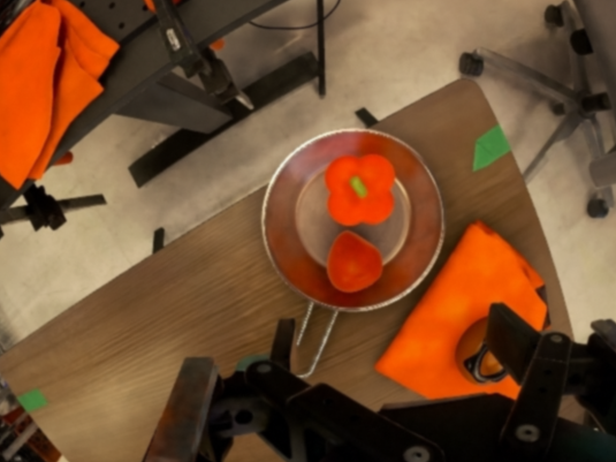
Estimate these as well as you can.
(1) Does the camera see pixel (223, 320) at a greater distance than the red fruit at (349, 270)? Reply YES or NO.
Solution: YES
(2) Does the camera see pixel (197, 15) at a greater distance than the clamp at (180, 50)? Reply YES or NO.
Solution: YES
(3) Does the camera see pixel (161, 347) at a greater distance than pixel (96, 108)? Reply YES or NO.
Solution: YES
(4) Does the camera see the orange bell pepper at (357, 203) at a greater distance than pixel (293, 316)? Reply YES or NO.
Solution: NO
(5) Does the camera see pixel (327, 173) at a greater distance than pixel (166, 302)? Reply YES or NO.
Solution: NO
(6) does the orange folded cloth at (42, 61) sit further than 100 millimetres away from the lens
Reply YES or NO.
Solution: YES
